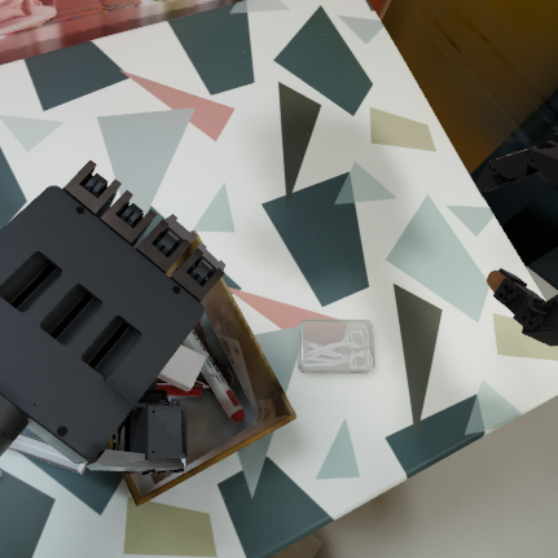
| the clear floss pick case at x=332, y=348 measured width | 2.3 inches |
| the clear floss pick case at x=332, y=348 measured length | 3.3 inches |
